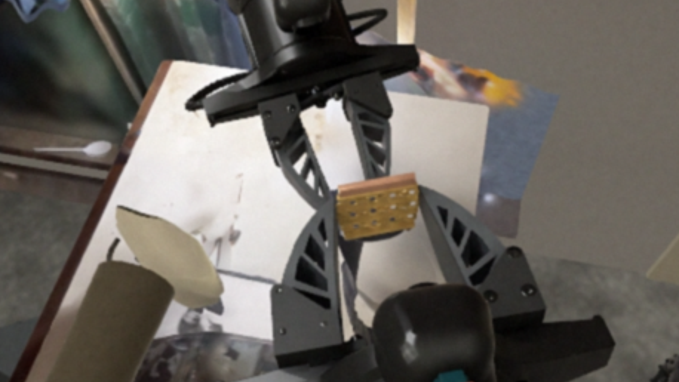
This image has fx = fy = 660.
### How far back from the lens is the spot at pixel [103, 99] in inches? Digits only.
49

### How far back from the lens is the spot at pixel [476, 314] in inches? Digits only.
7

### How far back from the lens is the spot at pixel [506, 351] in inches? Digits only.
9

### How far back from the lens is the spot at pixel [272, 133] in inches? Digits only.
17

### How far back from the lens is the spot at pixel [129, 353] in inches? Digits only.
22

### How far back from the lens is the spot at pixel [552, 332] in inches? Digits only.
10

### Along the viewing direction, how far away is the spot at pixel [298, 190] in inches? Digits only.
17

